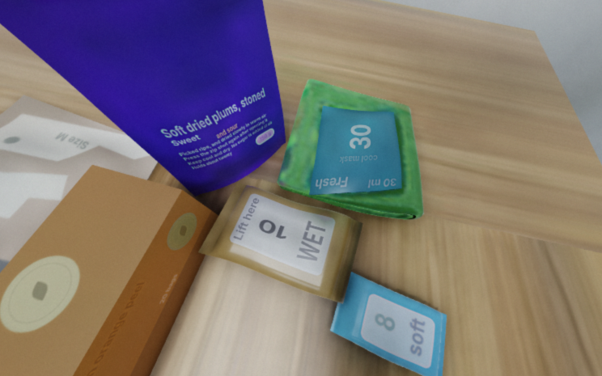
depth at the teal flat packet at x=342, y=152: 18.9 cm
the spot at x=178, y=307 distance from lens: 15.5 cm
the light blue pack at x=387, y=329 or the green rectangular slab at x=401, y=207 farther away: The green rectangular slab
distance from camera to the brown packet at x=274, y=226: 15.9 cm
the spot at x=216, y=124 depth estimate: 15.3 cm
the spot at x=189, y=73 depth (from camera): 12.1 cm
